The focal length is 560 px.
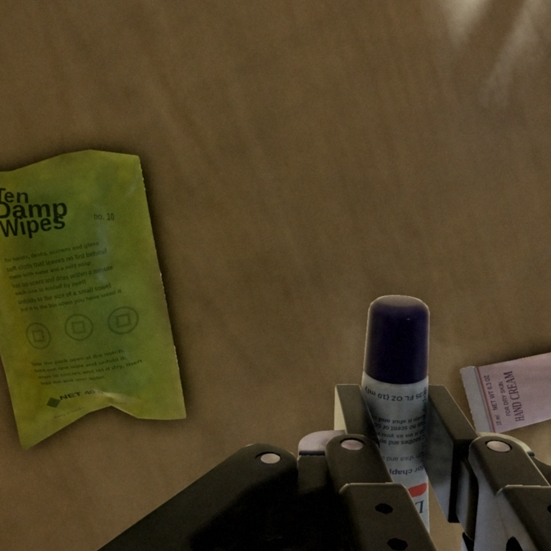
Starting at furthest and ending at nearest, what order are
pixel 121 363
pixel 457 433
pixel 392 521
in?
pixel 121 363, pixel 457 433, pixel 392 521

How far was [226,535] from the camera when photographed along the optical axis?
0.098m

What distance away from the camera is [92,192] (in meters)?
0.183

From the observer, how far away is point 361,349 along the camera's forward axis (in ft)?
0.681

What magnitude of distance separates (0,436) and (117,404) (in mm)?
50

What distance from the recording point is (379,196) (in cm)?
19.7

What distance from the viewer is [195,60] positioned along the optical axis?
0.188 metres

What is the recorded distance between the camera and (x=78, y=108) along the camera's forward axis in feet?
0.626

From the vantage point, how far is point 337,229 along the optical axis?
0.199 metres

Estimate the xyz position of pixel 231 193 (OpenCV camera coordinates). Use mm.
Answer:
(-15, -28, 197)

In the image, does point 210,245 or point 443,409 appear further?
point 210,245

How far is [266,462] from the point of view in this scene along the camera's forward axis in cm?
11.4

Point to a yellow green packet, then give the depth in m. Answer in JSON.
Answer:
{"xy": [50, 223], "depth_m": 0.181}

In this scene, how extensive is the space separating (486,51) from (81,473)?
212mm

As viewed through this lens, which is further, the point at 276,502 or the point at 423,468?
the point at 423,468

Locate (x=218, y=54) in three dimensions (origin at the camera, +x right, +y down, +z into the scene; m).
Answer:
(-0.019, -0.073, 0.188)

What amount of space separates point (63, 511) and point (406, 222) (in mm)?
172

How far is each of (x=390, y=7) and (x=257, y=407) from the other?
0.147 meters
